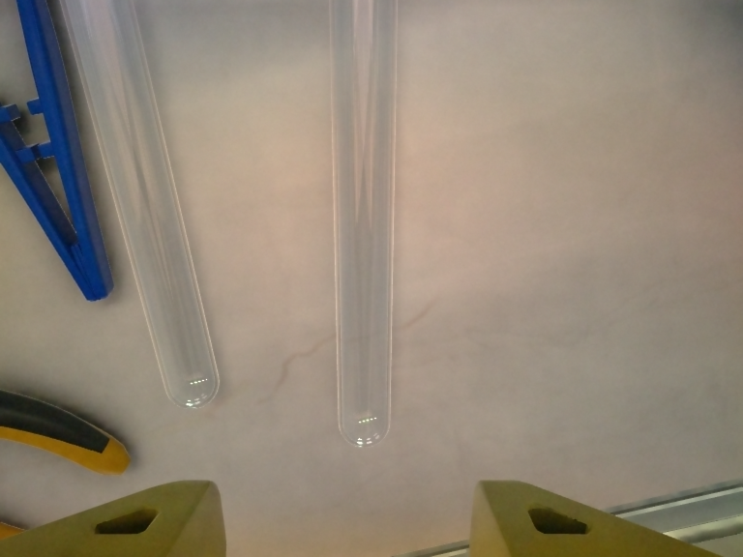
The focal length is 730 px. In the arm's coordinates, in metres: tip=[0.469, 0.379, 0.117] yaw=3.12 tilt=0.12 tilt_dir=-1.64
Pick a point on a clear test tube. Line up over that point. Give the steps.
Clear test tube: pixel (371, 67)
Where the gripper would land: (355, 265)
Offset right in the picture: about 0.004 m
Offset up in the picture: about 0.042 m
Picture right, in the arm's axes = (cos(yaw), sin(yaw)) = (cos(3.12), sin(3.12)) = (-1.000, 0.022)
Picture up, in the arm's axes = (-sin(yaw), cos(yaw)) = (-0.022, -1.000)
Move = offset right * picture right + offset up * picture up = 0.004 * (-1.000, 0.022) + 0.042 * (-0.022, -1.000) = (-0.005, -0.042) m
New position = tip + move = (0.469, 0.379) + (-0.005, -0.042) = (0.464, 0.337) m
Distance to move = sqrt((-0.005)^2 + (-0.042)^2) = 0.042 m
Lined up to begin with (within 0.02 m)? 0.042 >= 0.02, so no
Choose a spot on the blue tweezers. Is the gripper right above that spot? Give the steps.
Blue tweezers: pixel (20, 159)
Where the gripper would land: (355, 265)
Offset right in the picture: about -0.072 m
Offset up in the picture: about 0.022 m
Picture right, in the arm's axes = (cos(yaw), sin(yaw)) = (cos(3.12), sin(3.12)) = (-1.000, 0.022)
Picture up, in the arm's axes = (-sin(yaw), cos(yaw)) = (-0.022, -1.000)
Move = offset right * picture right + offset up * picture up = -0.072 * (-1.000, 0.022) + 0.022 * (-0.022, -1.000) = (0.072, -0.024) m
New position = tip + move = (0.469, 0.379) + (0.072, -0.024) = (0.541, 0.355) m
Distance to move = sqrt(0.072^2 + (-0.024)^2) = 0.076 m
Lined up (within 0.02 m)? 0.076 >= 0.02, so no
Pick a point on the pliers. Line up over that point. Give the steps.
Pliers: pixel (24, 423)
Where the gripper would land: (355, 265)
Offset right in the picture: about -0.080 m
Offset up in the picture: about -0.041 m
Picture right, in the arm's axes = (cos(yaw), sin(yaw)) = (cos(3.12), sin(3.12)) = (-1.000, 0.022)
Picture up, in the arm's axes = (-sin(yaw), cos(yaw)) = (-0.022, -1.000)
Move = offset right * picture right + offset up * picture up = -0.080 * (-1.000, 0.022) + (-0.041) * (-0.022, -1.000) = (0.081, 0.039) m
New position = tip + move = (0.469, 0.379) + (0.081, 0.039) = (0.550, 0.418) m
Distance to move = sqrt(0.081^2 + 0.039^2) = 0.090 m
Lined up to begin with (within 0.02 m)? 0.090 >= 0.02, so no
